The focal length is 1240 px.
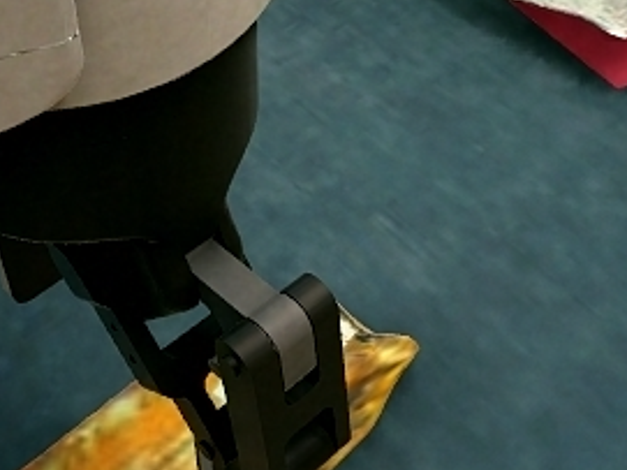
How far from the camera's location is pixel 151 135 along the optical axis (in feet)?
0.762

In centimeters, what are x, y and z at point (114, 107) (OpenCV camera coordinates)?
(-3.5, -2.3, 22.2)

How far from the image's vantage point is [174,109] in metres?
0.231

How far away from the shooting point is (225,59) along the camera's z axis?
0.235 m

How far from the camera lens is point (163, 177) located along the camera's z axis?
0.798 ft

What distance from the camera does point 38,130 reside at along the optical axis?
0.733 feet

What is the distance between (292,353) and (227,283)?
0.067 ft

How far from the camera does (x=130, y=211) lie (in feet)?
0.809

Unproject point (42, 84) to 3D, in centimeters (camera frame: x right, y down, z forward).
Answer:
(-4.3, -2.4, 19.9)

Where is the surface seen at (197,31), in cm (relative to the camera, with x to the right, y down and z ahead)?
(-2.0, -3.4, 21.0)

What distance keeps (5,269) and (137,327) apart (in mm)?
93

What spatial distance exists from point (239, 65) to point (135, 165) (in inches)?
1.11

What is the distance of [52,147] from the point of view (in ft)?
0.745

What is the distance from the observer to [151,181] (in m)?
0.242

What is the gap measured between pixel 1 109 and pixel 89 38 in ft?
0.059

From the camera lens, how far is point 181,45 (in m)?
0.209
